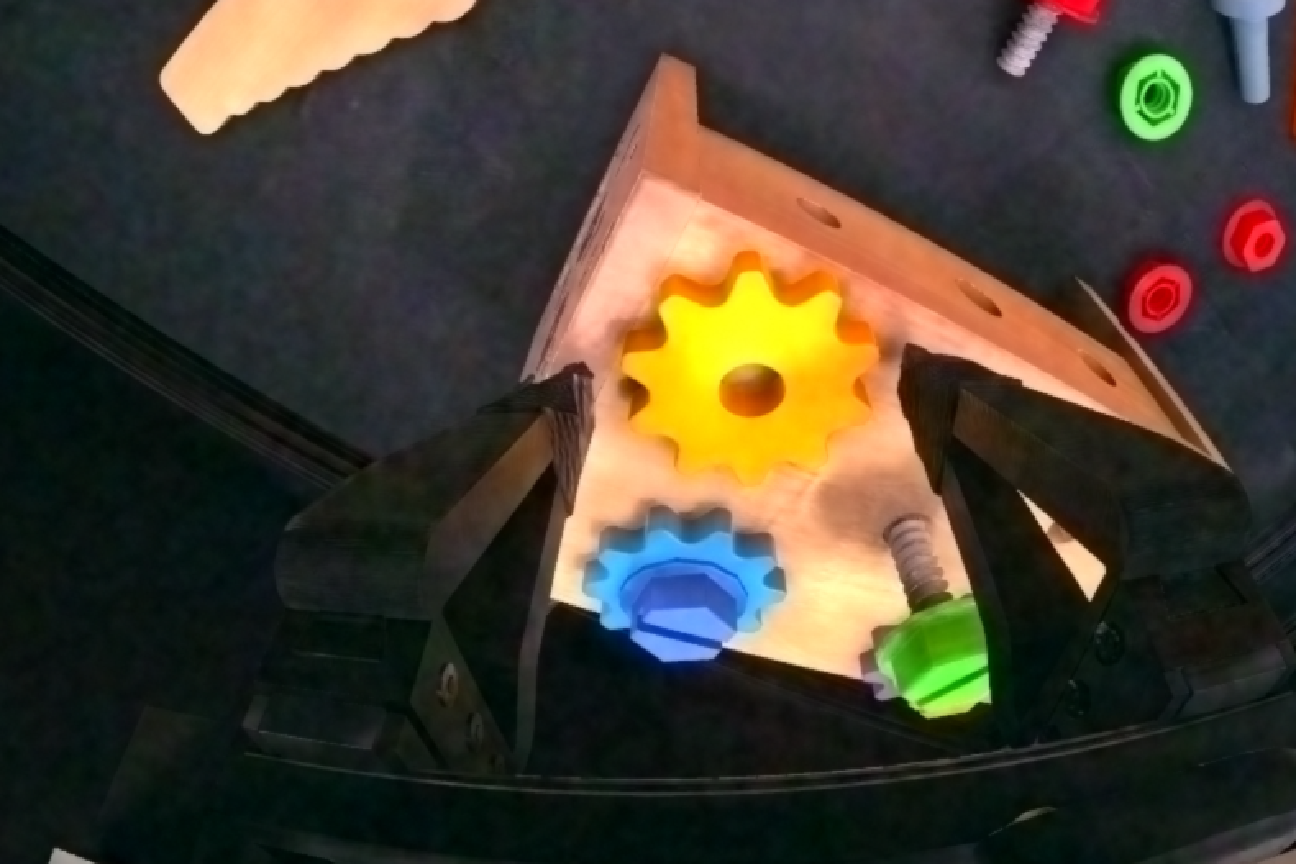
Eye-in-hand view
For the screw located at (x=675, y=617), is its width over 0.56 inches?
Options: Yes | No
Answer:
Yes
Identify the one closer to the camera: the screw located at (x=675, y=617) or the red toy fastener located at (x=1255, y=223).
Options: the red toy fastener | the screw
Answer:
the screw
